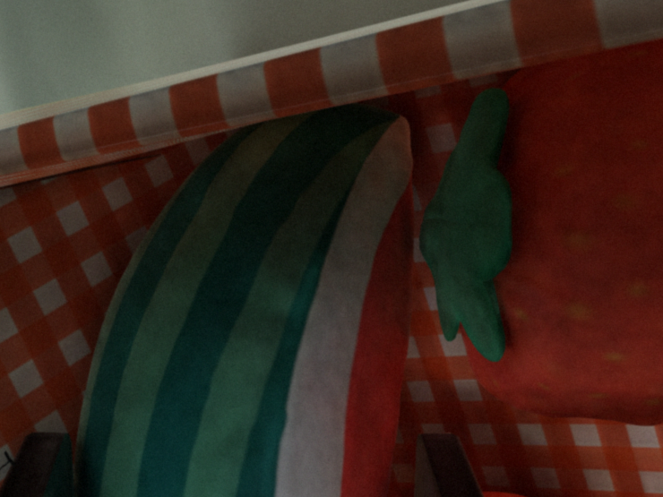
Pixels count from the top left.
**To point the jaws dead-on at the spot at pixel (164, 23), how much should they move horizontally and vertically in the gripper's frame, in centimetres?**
The in-plane displacement from the gripper axis to the spot at pixel (164, 23) amounts to 1.7 centimetres left and 6.8 centimetres up.

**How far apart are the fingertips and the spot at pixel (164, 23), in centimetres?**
9.8 centimetres away.

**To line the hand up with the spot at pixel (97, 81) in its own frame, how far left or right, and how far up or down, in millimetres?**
The gripper should go 35 millimetres left and 53 millimetres up.

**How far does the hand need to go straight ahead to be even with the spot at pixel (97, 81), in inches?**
Around 3.3 inches to go.

